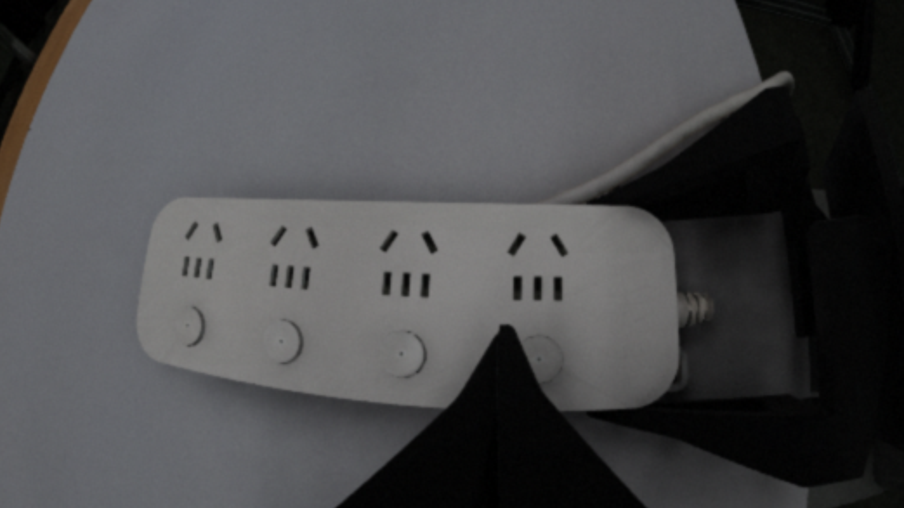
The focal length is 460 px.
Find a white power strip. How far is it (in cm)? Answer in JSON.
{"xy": [406, 311], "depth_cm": 13.8}
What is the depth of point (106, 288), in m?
0.168
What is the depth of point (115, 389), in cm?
15.0
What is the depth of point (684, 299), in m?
0.147
